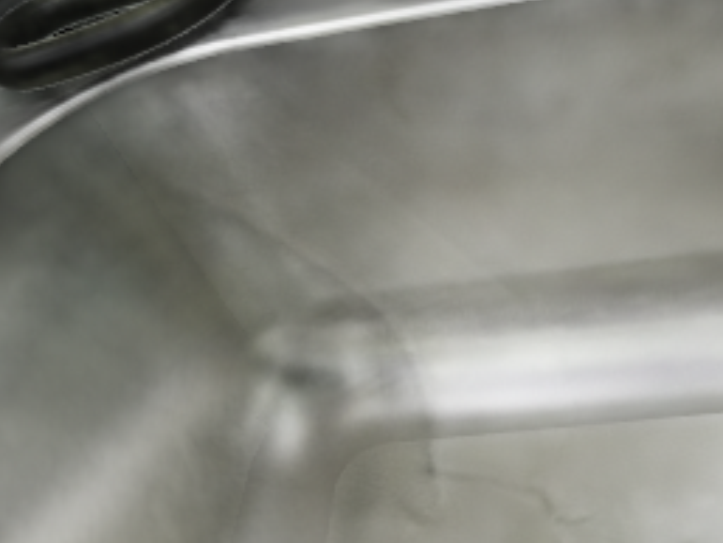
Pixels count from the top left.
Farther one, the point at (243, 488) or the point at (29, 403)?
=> point at (243, 488)
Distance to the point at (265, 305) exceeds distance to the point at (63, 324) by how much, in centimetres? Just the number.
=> 5.2
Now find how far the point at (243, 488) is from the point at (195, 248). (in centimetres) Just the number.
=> 7.8
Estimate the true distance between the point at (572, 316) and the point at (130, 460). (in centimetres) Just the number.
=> 13.8
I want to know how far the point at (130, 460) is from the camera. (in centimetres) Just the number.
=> 19.3
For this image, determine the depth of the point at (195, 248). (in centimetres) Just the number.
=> 20.5
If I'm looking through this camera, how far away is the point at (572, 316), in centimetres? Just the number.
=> 21.8
